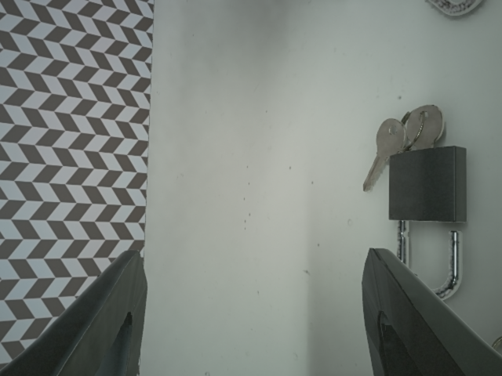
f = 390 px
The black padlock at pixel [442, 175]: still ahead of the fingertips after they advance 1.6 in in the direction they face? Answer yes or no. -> Yes.
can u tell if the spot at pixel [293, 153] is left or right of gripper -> Right.
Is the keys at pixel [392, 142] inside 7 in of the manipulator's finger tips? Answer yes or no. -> Yes.
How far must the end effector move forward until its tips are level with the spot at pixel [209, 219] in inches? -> 7.8 in.
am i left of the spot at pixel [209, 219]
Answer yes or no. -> No.
